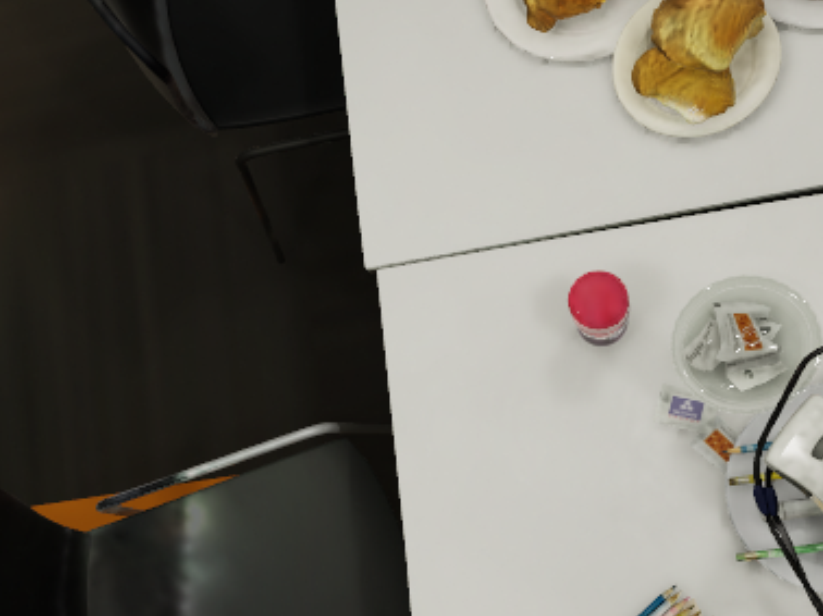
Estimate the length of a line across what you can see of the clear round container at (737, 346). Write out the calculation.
Real size ~ 12.5 cm
Opposite edges: (697, 398), (787, 283)
Size in the image = sqrt((787 - 697)**2 + (398 - 283)**2) = 146 px
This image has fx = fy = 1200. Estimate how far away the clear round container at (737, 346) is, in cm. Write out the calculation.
Depth = focal length * real size / size in the image = 1200 * 12.5 / 146 = 102.7 cm
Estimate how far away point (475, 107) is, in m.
1.209
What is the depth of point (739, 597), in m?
1.095
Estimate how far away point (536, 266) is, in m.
1.177
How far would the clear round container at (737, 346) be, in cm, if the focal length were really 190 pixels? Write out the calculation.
Depth = focal length * real size / size in the image = 190 * 12.5 / 146 = 16.3 cm
